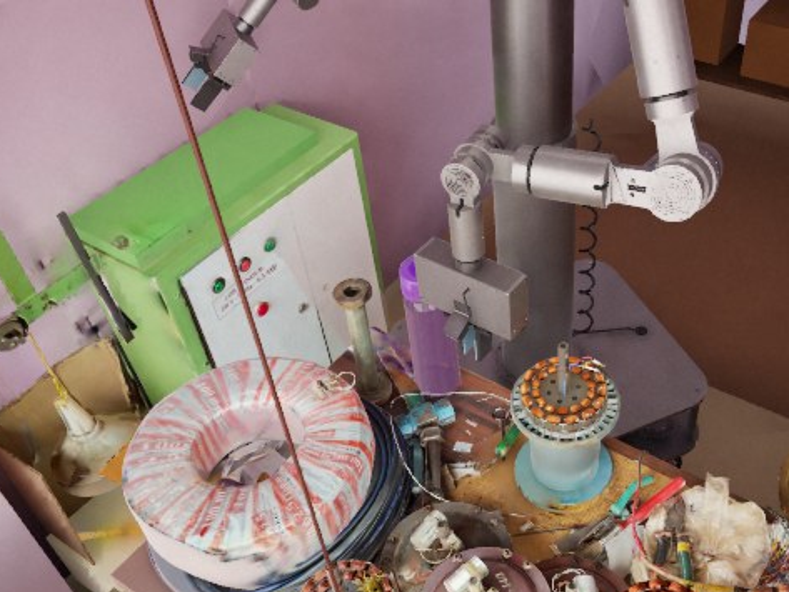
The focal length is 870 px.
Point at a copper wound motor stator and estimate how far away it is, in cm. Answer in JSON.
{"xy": [562, 389], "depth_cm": 120.1}
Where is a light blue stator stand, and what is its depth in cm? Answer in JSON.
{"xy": [562, 487], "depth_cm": 129.1}
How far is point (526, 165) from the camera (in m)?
1.018
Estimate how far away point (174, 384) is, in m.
1.882
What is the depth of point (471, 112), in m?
2.846
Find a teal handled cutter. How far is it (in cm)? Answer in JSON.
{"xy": [609, 519], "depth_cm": 126.0}
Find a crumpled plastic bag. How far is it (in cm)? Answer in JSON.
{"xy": [743, 531], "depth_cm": 122.6}
